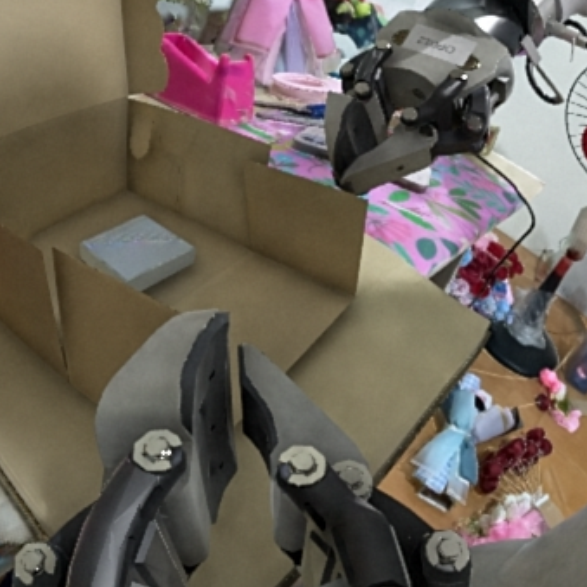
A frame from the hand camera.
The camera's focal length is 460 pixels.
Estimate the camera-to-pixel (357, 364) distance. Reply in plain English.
The distance from the camera to pixel (357, 364) is 0.232 m.
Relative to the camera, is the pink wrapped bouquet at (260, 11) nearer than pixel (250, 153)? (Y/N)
N
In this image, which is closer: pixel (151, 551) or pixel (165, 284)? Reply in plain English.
Of the two, pixel (151, 551) and pixel (165, 284), the one nearest the camera is pixel (151, 551).
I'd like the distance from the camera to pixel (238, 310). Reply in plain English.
From the lens, pixel (238, 310) is about 0.237 m away.
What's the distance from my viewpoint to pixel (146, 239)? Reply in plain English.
Pixel (146, 239) is at a depth of 0.251 m.
